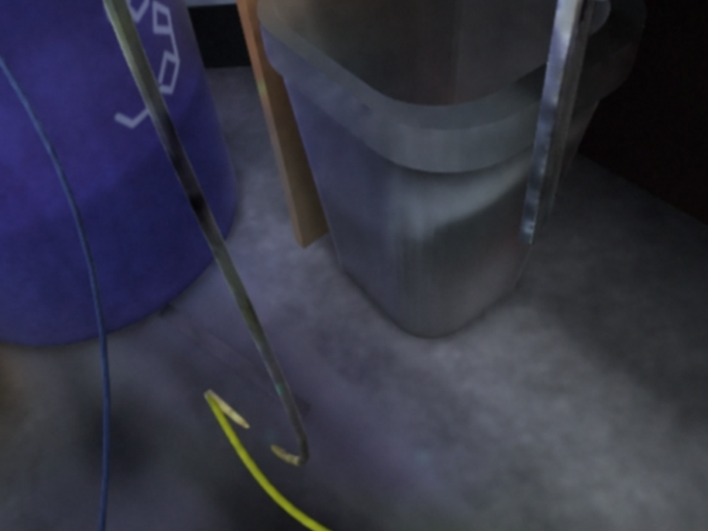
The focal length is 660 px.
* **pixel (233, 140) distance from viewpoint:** 42.5 inches
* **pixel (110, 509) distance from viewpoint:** 28.3 inches
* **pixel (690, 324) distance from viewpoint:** 31.3 inches
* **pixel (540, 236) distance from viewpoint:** 35.3 inches
